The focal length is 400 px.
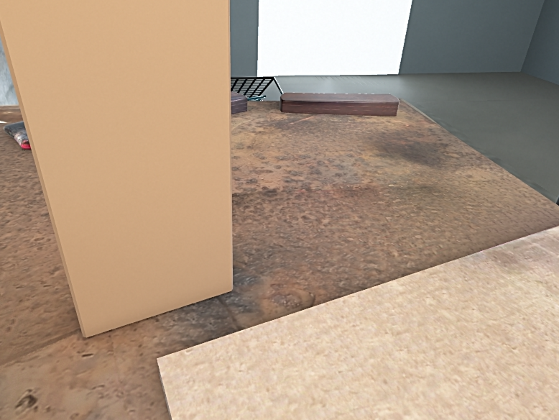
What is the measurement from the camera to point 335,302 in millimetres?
301

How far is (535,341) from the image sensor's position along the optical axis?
0.930 ft

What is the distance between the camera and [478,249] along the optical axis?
1.299 feet

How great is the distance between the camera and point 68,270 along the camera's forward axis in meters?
0.243

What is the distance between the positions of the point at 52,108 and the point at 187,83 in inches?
2.88

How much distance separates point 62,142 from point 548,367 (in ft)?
1.038

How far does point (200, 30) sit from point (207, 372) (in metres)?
0.200

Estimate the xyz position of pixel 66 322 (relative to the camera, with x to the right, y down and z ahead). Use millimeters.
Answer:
(-158, 83, 289)

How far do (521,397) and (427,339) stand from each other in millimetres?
55

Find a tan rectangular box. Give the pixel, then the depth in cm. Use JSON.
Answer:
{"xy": [107, 33], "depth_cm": 18.8}

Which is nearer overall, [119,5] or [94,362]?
[119,5]

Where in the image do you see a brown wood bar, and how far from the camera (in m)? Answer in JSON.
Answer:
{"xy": [362, 108], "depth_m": 0.700}

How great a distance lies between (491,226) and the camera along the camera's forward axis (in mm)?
430

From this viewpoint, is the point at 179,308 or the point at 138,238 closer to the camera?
the point at 138,238

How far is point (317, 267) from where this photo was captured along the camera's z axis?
35.9 cm

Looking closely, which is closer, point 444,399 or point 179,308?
point 444,399

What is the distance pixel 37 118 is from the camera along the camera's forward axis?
0.628 ft

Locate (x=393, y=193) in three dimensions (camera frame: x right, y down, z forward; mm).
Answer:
(131, -20, 477)

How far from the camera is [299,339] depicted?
271 millimetres
